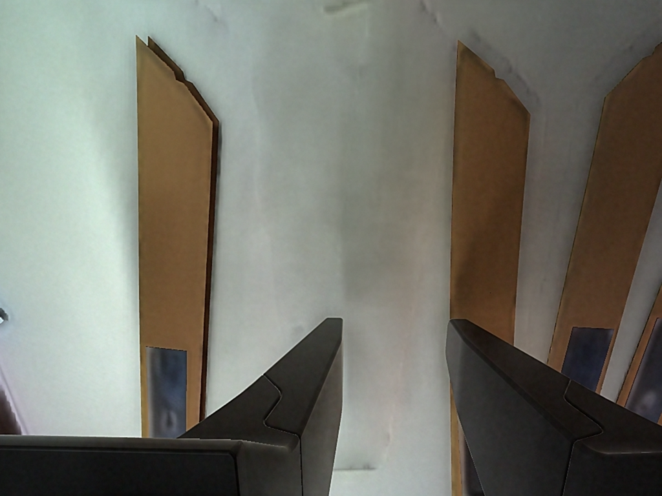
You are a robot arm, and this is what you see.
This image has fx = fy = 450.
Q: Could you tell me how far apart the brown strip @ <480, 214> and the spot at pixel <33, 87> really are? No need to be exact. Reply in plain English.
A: Roughly 11 centimetres.
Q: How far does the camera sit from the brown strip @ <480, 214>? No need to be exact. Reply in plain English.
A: Maybe 11 centimetres.
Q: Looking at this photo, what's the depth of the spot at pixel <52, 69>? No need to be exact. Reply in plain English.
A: Roughly 10 centimetres.
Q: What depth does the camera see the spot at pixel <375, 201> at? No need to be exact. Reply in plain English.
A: That's 11 centimetres.
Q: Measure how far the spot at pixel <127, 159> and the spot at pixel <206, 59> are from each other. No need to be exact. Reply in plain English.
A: My estimate is 3 centimetres.
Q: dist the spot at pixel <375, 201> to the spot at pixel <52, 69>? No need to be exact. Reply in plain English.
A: About 8 centimetres, straight-line.
